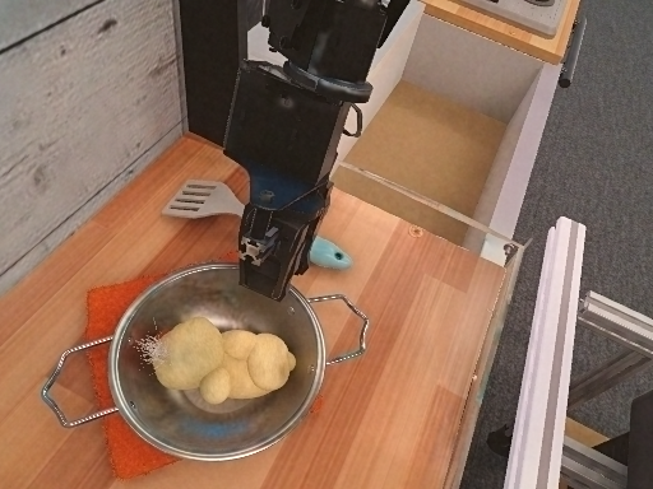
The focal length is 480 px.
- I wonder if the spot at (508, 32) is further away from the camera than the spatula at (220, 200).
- Yes
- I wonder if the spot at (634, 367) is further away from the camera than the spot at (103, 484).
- Yes
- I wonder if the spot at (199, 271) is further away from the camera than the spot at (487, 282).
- No
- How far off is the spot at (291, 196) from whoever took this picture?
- 195 millimeters
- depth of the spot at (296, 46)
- 190 millimeters
